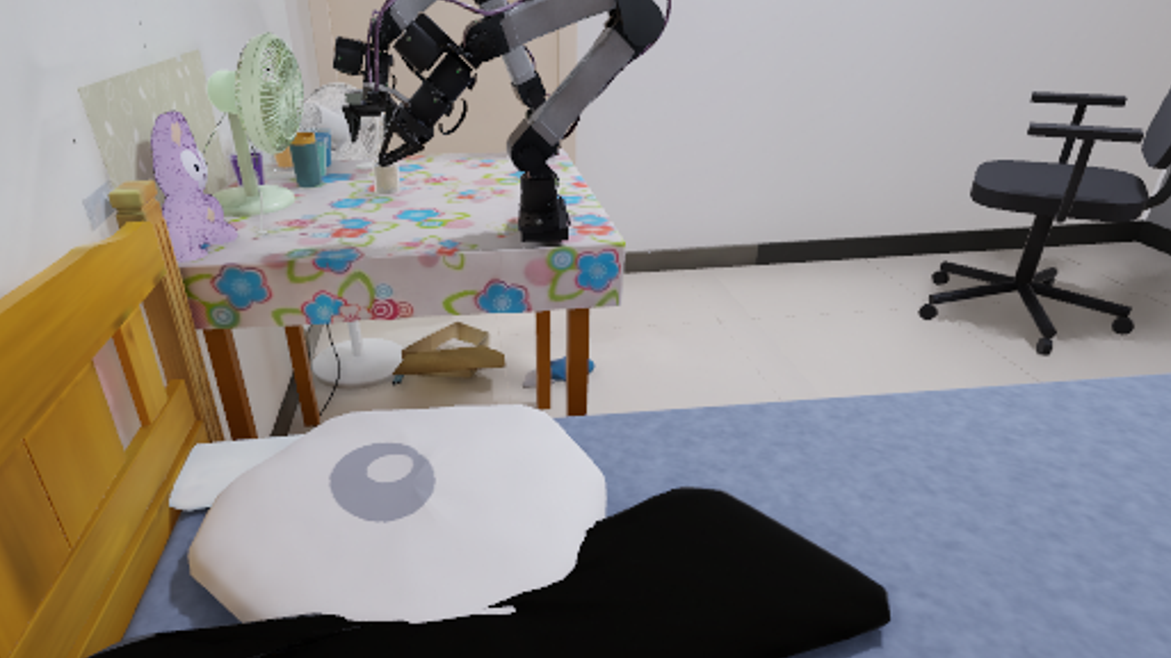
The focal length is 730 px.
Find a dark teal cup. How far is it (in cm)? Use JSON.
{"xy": [311, 158], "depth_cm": 163.6}
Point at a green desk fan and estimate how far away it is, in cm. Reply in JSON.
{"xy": [231, 90], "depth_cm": 139.7}
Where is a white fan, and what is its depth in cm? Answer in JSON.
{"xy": [377, 362], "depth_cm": 241.2}
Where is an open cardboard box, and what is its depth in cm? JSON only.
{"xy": [441, 366], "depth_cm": 225.0}
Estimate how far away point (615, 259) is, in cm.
129.2
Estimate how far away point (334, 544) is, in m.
0.951
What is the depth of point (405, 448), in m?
1.116
